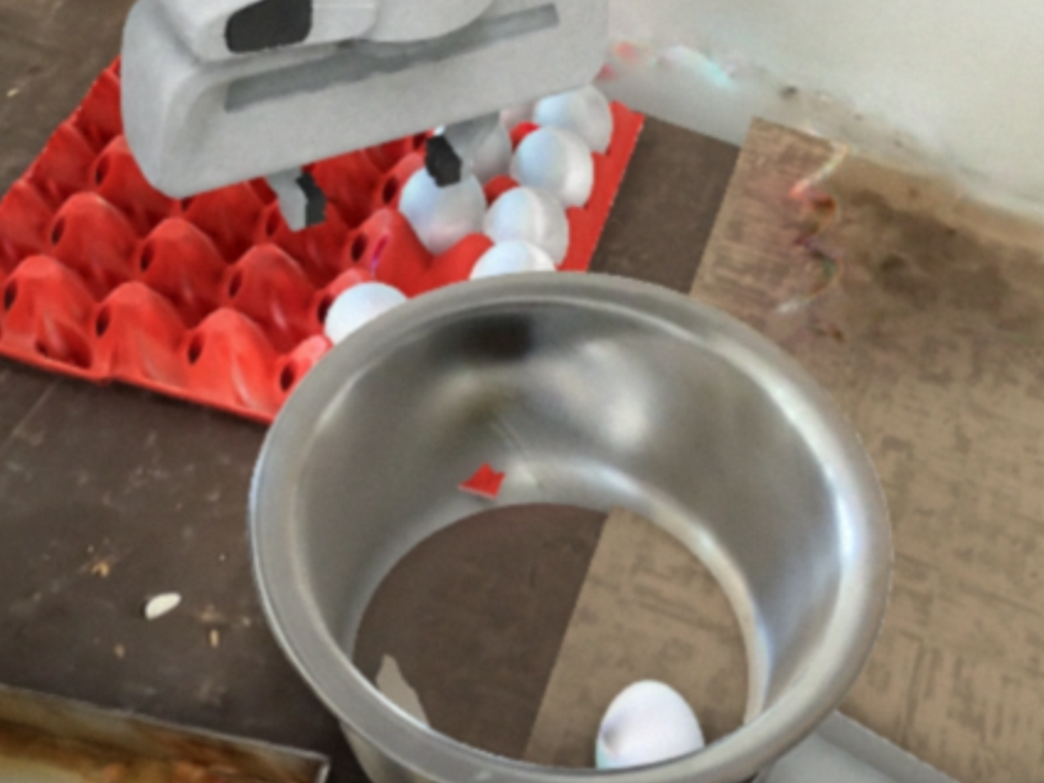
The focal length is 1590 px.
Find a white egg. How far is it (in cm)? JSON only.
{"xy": [565, 163], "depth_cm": 83.6}
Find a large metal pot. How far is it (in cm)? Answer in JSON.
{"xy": [766, 464], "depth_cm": 69.6}
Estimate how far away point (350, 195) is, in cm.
85.0
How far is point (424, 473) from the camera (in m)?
0.723
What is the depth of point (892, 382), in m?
0.852
